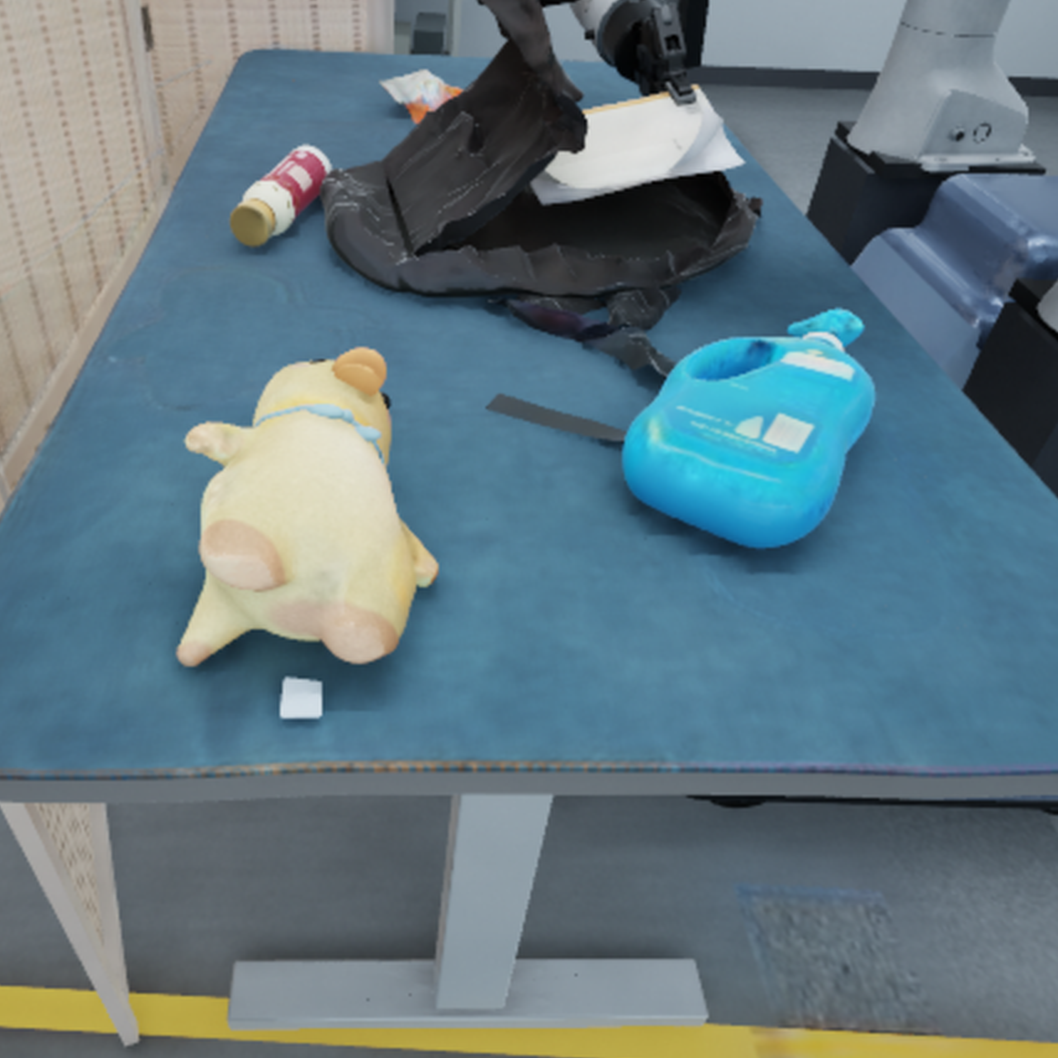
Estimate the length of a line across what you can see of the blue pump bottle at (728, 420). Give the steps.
Physical size ≈ 12.8 cm
Edge pixels: (661, 391), (842, 470)
Apparent size = √((842 − 661)² + (470 − 391)²) = 197 px
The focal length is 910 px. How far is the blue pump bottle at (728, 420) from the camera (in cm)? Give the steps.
Distance = focal length × physical size ÷ apparent size = 910 × 12.8 ÷ 197 = 59.1 cm
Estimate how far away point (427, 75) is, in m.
1.24
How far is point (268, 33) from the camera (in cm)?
148.6
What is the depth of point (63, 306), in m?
1.06
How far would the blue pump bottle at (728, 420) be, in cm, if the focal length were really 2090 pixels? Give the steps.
Distance = focal length × physical size ÷ apparent size = 2090 × 12.8 ÷ 197 = 135.8 cm
